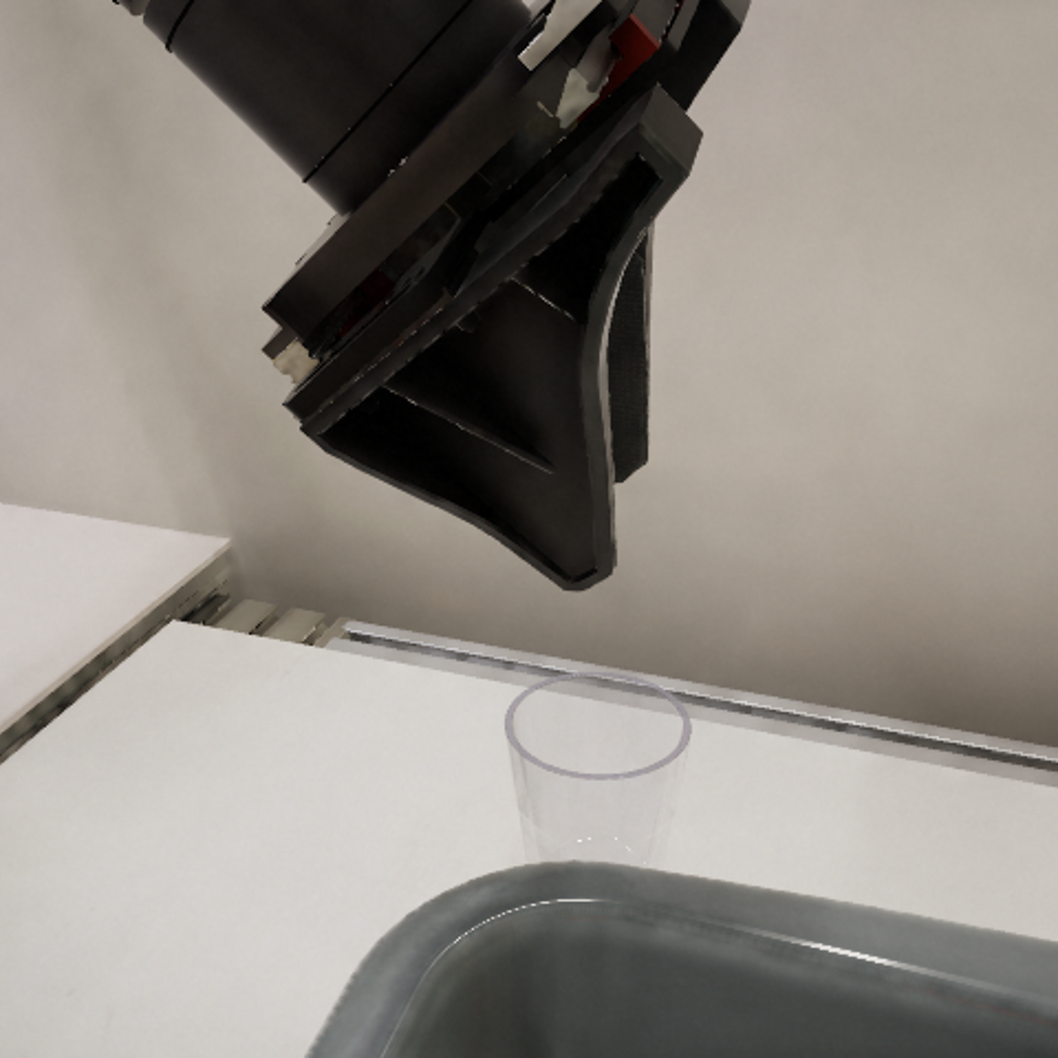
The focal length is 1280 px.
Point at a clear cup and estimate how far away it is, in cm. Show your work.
Position in the image: (629, 754)
Opposite edges: (509, 765), (682, 773)
Apparent size = √((682 − 509)² + (773 − 765)²) = 173 px
Real size ≈ 5.9 cm
Depth = focal length × real size / apparent size = 1280 × 5.9 / 173 = 43.7 cm
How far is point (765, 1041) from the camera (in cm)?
24.9
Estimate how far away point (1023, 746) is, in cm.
56.7
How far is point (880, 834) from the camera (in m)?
0.498
